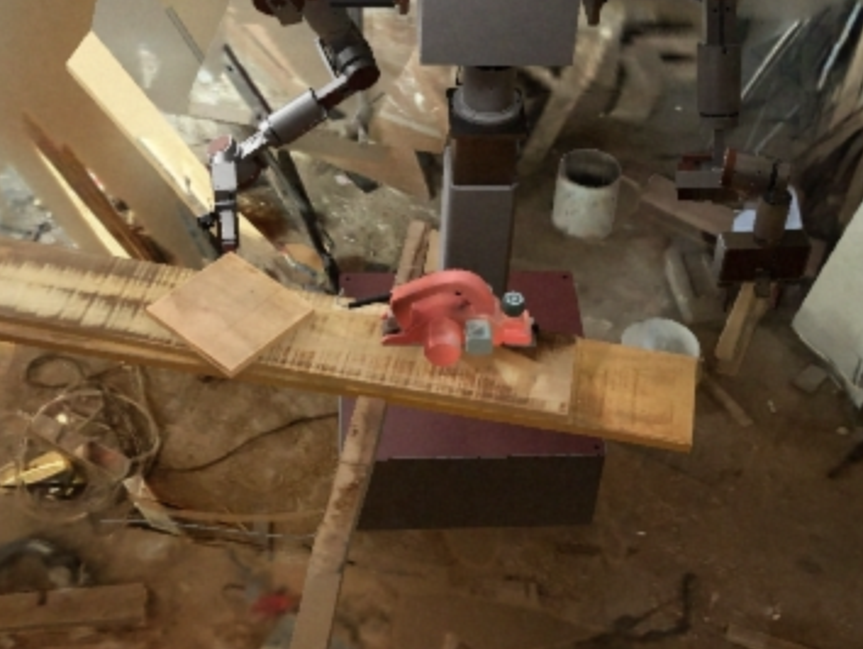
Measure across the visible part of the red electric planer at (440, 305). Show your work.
True span ≈ 15.8 cm
Edges: (434, 273), (452, 363)
Span in the image = √((452 − 434)² + (363 − 273)²) = 92 px
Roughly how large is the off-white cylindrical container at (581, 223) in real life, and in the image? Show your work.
True span ≈ 27.1 cm
Edges: (580, 241), (593, 149)
Span in the image = √((593 − 580)² + (241 − 149)²) = 93 px
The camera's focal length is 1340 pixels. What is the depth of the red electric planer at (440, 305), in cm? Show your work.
Depth = focal length × true span / span in the image = 1340 × 15.8 / 92 = 230.1 cm
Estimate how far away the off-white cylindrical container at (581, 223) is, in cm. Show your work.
Depth = focal length × true span / span in the image = 1340 × 27.1 / 93 = 390.5 cm
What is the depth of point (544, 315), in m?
3.22
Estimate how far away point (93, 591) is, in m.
2.90
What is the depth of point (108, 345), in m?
2.35
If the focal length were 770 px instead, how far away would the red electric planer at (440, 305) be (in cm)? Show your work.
Depth = focal length × true span / span in the image = 770 × 15.8 / 92 = 132.2 cm
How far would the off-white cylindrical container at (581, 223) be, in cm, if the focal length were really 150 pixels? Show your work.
Depth = focal length × true span / span in the image = 150 × 27.1 / 93 = 43.7 cm
